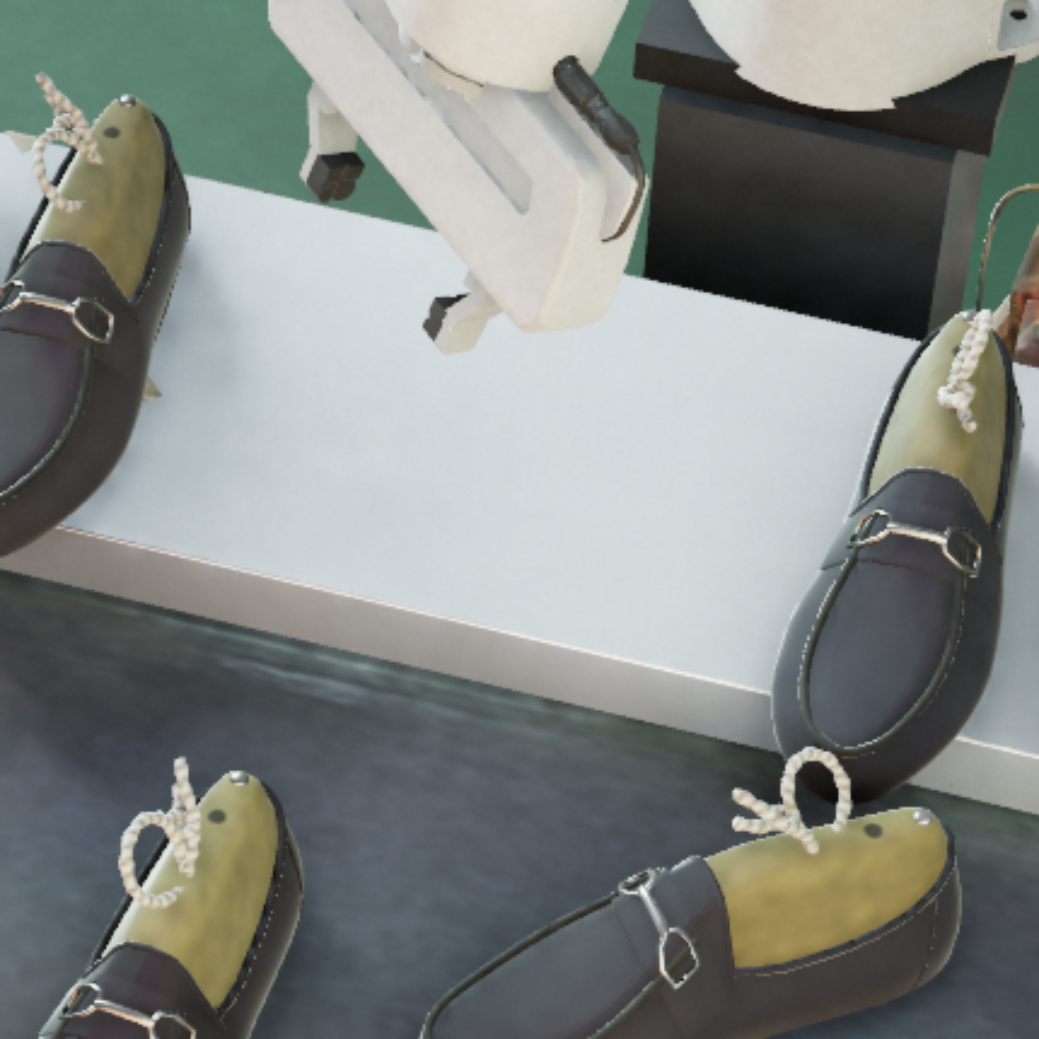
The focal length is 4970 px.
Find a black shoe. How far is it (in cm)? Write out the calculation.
Position in the image: (196, 921)
Endpoints: (91, 958), (250, 1036)
Span in the image = sqrt((250 - 91)**2 + (1036 - 958)**2) = 177 px
Physical span ~ 7.1 cm
Depth = focal length * physical span / span in the image = 4970 * 7.1 / 177 = 199.4 cm
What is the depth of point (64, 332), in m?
2.121
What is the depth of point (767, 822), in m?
1.954
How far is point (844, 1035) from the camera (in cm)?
201.3
